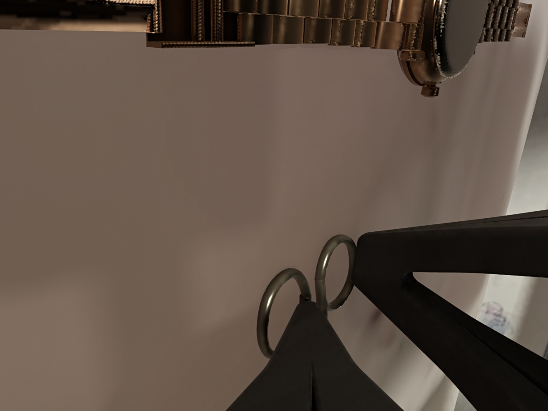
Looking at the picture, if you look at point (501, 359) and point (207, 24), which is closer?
point (207, 24)

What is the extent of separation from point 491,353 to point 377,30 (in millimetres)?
80

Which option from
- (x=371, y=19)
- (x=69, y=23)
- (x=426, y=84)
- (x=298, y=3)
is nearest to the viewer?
(x=69, y=23)

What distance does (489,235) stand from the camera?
98 mm

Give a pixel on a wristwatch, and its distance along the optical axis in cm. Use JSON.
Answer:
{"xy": [463, 23], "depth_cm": 11.7}

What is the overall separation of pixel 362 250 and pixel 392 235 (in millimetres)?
10

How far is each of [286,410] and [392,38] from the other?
8.3cm

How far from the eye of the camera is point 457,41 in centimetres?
11.8

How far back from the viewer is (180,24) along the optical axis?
6.4cm

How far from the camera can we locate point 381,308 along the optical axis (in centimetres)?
12.0

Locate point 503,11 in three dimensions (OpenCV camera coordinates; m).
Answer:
(0.085, -0.072, 0.170)

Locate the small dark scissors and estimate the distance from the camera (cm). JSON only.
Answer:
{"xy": [349, 243], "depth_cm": 12.1}

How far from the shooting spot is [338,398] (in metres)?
0.066

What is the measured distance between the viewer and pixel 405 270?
11.4cm

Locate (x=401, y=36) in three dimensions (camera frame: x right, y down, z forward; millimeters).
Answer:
(30, -39, 106)

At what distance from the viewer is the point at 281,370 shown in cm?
7.5

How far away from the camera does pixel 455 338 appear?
107mm

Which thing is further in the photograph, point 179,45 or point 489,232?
point 489,232

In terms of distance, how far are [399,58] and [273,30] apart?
53 millimetres
